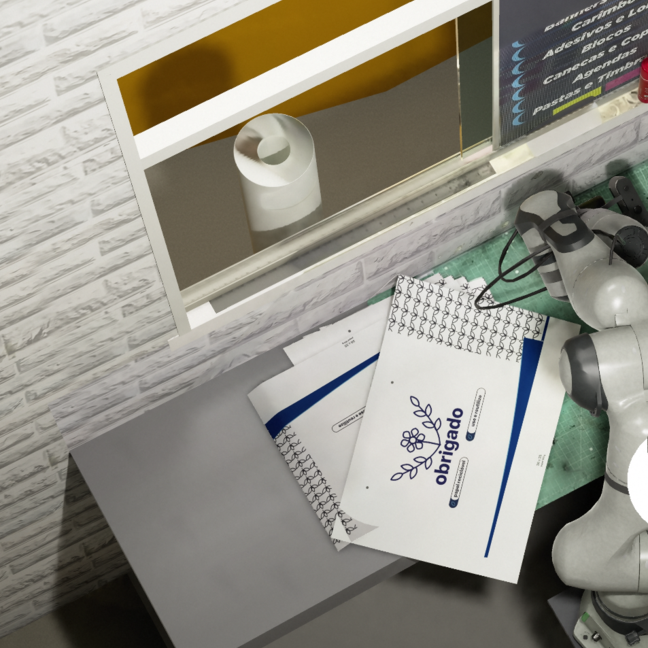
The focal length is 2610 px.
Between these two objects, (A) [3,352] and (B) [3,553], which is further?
(B) [3,553]

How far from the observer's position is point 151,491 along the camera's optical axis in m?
4.408

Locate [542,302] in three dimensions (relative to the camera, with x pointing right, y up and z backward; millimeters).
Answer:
(377, 37, -4488)

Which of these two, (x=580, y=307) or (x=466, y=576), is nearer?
(x=580, y=307)

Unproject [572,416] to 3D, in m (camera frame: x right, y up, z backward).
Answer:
(0.421, -0.156, -4.415)

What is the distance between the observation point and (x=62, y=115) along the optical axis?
3.443m

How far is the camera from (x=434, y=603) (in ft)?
16.645

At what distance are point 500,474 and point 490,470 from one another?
0.060ft

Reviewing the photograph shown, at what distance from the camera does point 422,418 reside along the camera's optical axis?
4401mm

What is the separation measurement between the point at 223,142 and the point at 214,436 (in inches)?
45.22

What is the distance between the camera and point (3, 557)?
185.92 inches

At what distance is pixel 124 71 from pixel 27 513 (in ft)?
4.533

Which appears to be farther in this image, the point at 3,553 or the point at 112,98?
the point at 3,553

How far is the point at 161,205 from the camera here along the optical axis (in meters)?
5.393

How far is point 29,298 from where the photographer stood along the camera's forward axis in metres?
3.862

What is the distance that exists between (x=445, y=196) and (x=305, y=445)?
1.593ft

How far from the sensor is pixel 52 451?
4.406 m
